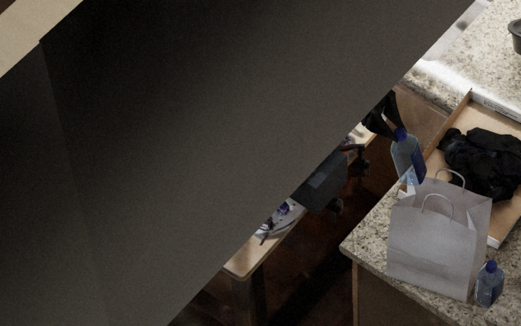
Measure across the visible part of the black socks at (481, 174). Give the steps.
True span ≈ 7.3 cm
Edge pixels: (471, 182), (493, 167)
Apparent span = √((493 − 471)² + (182 − 167)²) = 27 px
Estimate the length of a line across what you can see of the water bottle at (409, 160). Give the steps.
True span ≈ 7.4 cm
Edge pixels: (394, 165), (423, 156)
Apparent span = √((423 − 394)² + (165 − 156)²) = 30 px
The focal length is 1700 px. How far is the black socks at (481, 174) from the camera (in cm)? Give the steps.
Depth = focal length × true span ÷ apparent span = 1700 × 7.3 ÷ 27 = 459.6 cm
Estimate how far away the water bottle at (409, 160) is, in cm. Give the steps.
Depth = focal length × true span ÷ apparent span = 1700 × 7.4 ÷ 30 = 419.3 cm
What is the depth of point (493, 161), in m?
4.696
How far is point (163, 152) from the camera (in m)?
2.356
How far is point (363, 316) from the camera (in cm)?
490.6
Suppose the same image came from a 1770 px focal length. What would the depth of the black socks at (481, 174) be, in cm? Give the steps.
Depth = focal length × true span ÷ apparent span = 1770 × 7.3 ÷ 27 = 478.6 cm
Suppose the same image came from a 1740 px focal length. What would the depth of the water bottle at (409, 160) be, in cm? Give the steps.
Depth = focal length × true span ÷ apparent span = 1740 × 7.4 ÷ 30 = 429.2 cm
